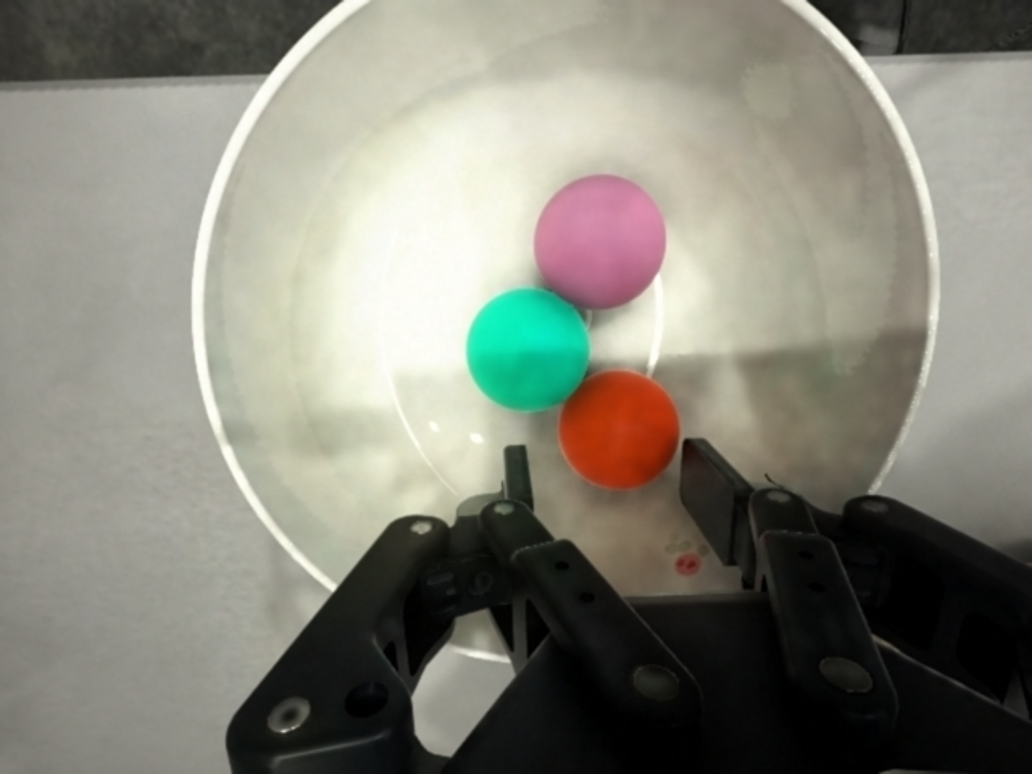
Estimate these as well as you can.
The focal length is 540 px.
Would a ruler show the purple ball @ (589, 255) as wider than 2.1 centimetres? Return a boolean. True
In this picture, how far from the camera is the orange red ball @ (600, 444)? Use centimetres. 16.3 centimetres
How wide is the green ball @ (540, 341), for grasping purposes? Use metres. 0.038 metres
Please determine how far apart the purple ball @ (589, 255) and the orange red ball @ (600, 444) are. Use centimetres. 5.5 centimetres
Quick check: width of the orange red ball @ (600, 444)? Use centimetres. 3.8 centimetres
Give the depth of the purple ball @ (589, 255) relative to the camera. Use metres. 0.148 metres
